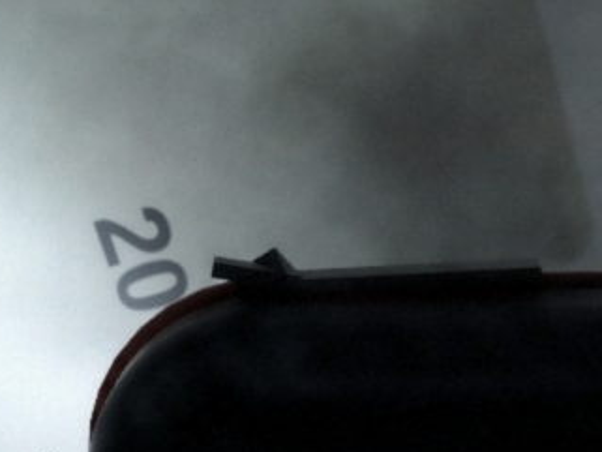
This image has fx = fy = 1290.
Of the spot at column 267, row 51 and the spot at column 233, row 419, the lower depth value goes to the spot at column 233, row 419.
From the lens, the spot at column 426, row 197 is about 19 centimetres away.
The vector from the spot at column 426, row 197 to the spot at column 259, row 68 has a length of 3 centimetres.
